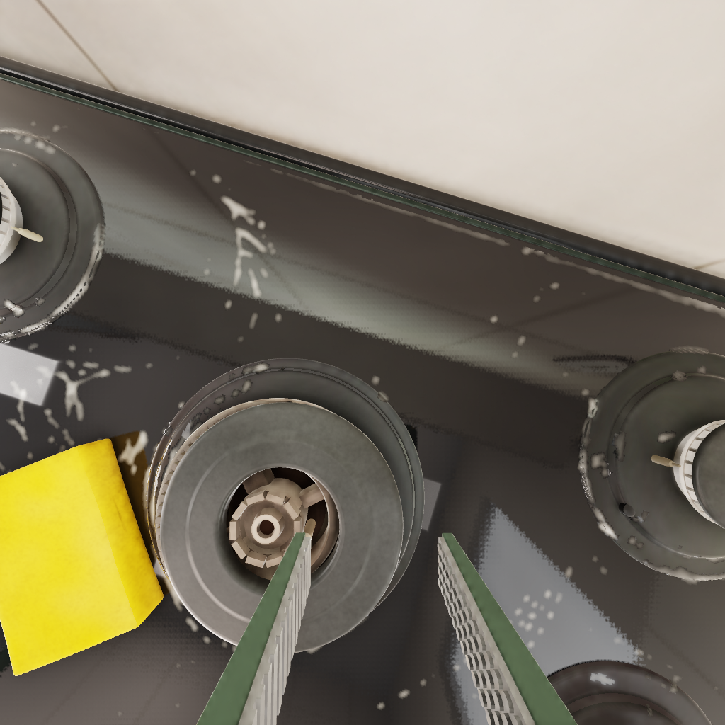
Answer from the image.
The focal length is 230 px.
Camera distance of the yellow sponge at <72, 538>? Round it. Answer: 14 centimetres
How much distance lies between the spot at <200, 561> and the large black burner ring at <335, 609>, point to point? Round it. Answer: 8 centimetres
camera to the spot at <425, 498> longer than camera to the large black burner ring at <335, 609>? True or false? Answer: true
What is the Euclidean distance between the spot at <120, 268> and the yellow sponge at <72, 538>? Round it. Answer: 18 centimetres
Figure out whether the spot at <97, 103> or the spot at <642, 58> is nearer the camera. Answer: the spot at <642, 58>
